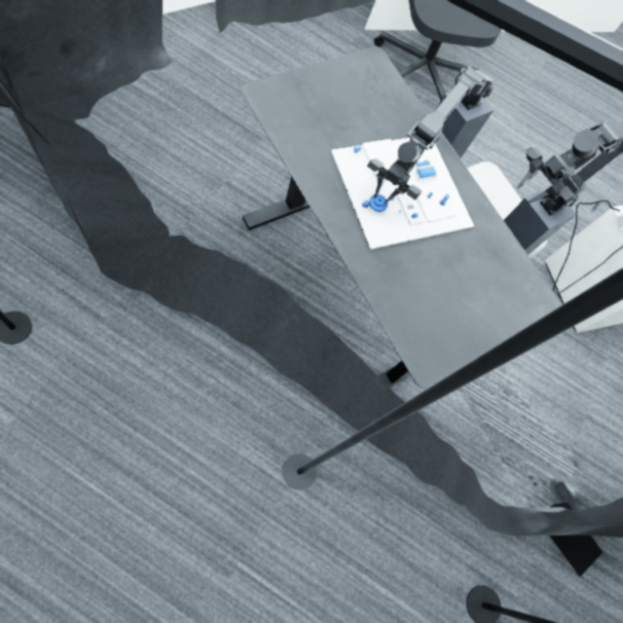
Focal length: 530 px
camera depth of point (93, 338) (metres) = 2.16
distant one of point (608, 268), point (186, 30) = point (186, 30)
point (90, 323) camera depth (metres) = 2.18
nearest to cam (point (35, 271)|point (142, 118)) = point (35, 271)
